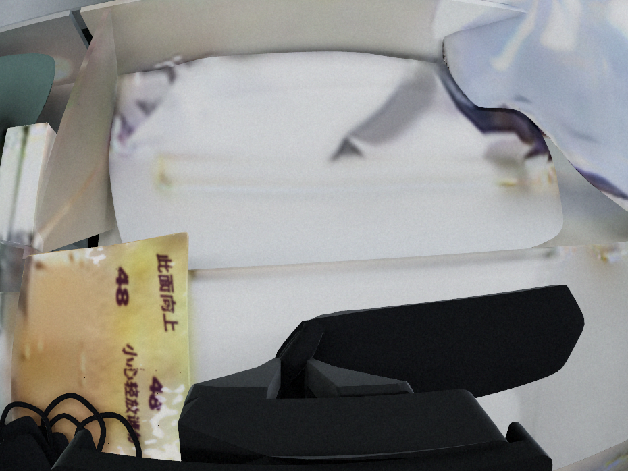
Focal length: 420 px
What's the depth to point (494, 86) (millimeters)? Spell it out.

Five hundred fifty-seven millimetres.

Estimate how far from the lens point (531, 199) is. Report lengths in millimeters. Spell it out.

Five hundred twenty-six millimetres.

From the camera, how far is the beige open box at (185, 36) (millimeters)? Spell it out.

Five hundred seventeen millimetres.

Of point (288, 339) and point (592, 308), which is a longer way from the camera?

Point (592, 308).

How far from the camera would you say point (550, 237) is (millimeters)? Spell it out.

Five hundred twenty-three millimetres.

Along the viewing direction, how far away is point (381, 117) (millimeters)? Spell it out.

Five hundred thirty-eight millimetres.

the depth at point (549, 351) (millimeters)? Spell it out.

One hundred eighty-seven millimetres.

